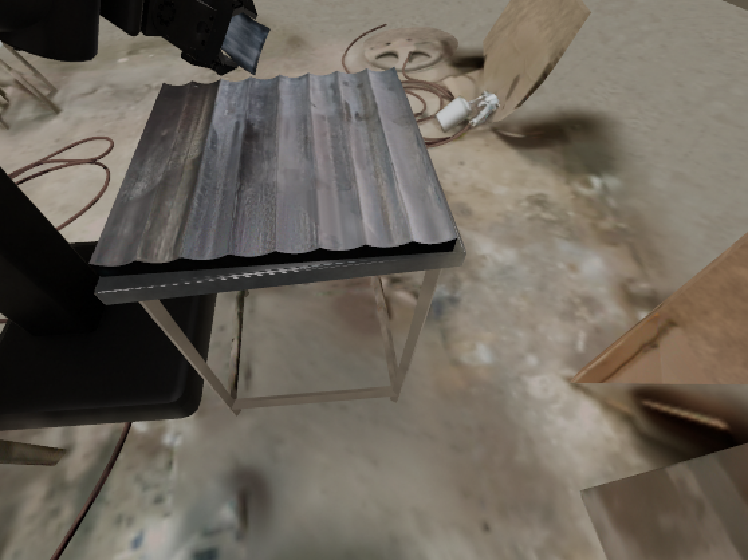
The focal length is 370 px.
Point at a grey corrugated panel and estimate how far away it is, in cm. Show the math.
Position in the image: (184, 188)
Opposite edges: (122, 180), (428, 158)
Size in the image = √((428 - 122)² + (180 - 158)²) = 307 px
Physical size ≈ 49.2 cm
Distance from the camera = focal length · physical size / size in the image = 370 · 49.2 / 307 = 59.3 cm
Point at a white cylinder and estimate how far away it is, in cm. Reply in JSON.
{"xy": [457, 105], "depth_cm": 174.8}
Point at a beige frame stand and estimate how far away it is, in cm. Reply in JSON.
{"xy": [158, 312], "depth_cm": 62.9}
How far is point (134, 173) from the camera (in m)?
0.603
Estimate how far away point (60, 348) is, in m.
0.989
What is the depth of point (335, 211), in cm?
54.0
